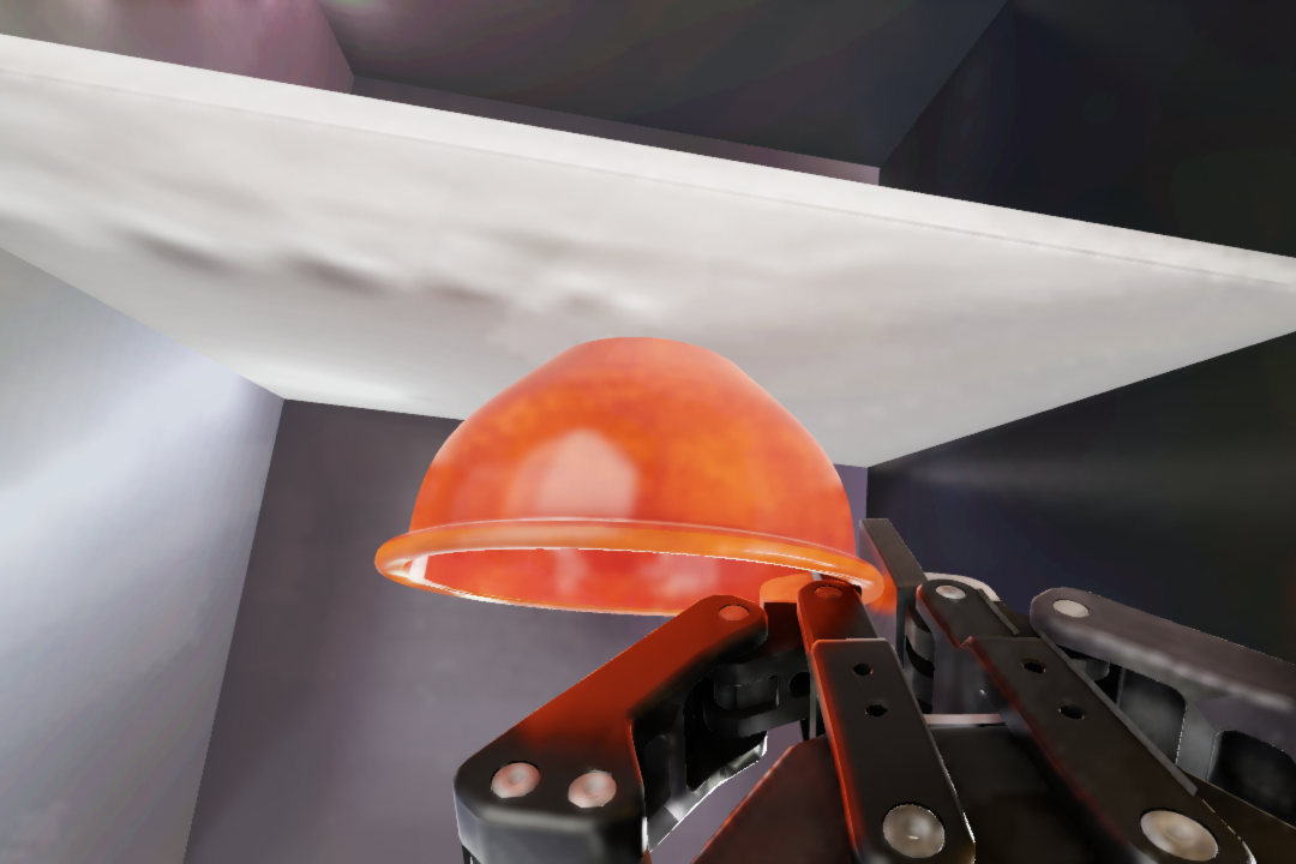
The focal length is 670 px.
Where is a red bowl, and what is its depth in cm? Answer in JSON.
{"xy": [544, 491], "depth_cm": 11.1}
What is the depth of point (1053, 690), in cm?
8.6
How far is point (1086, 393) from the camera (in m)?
0.195
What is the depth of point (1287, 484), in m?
0.139
